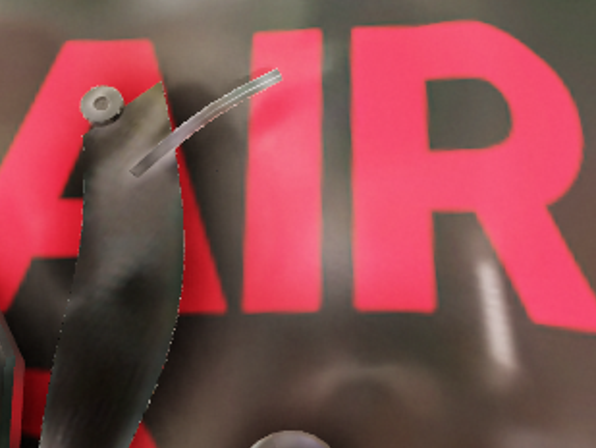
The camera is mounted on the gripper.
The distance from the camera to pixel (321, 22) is 16.7cm.
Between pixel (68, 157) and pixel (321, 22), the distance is 5.4cm.
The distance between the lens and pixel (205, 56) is 16.7cm.
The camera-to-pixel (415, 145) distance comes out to 15.6cm.
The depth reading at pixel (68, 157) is 16.1cm.
